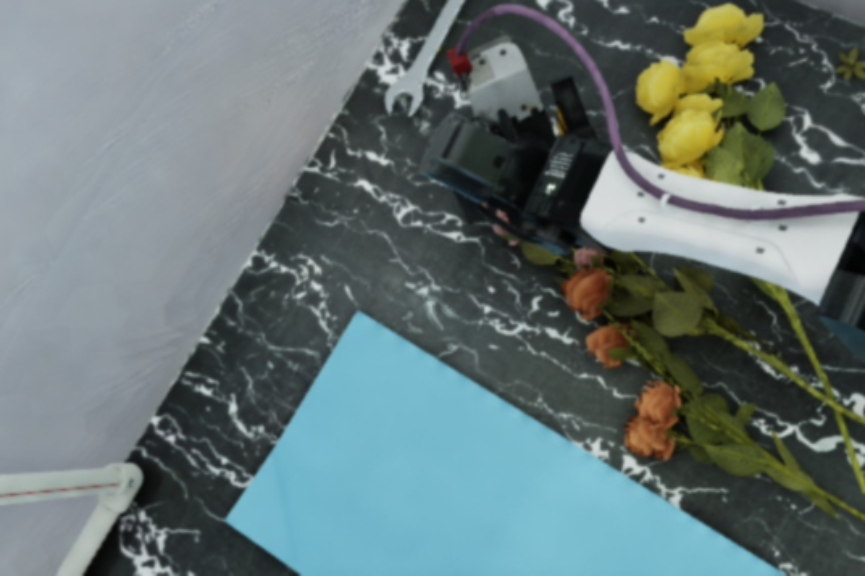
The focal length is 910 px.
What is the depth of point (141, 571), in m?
0.992
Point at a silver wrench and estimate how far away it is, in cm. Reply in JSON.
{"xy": [415, 81], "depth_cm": 101.4}
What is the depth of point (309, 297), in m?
1.005
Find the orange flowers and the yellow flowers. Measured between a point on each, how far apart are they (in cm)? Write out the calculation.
Orange flowers: pixel (659, 436), depth ≈ 83.8 cm
Yellow flowers: pixel (739, 152), depth ≈ 86.3 cm
Gap across the image ≈ 27.8 cm
Depth gap = 86.3 − 83.8 = 2.5 cm
Distance = √(gap across the image² + depth gap²) = √(27.8² + 2.5²) = 27.9 cm
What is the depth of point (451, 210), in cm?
97.9
